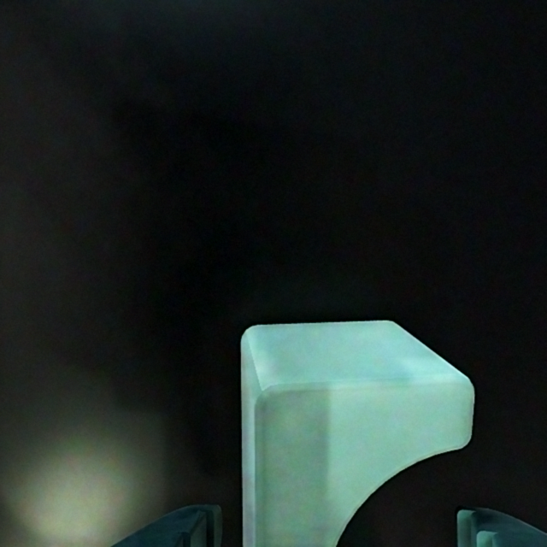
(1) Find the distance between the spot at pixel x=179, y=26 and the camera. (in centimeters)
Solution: 7.9
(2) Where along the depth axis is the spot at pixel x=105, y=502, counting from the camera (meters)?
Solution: 0.092
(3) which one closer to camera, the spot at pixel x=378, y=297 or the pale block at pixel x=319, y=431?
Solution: pale block at pixel x=319, y=431
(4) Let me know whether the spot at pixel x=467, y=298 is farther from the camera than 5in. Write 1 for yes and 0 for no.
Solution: 0
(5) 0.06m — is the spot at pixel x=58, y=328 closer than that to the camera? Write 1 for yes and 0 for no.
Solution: 0
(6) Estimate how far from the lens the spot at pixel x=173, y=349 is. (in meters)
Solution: 0.088
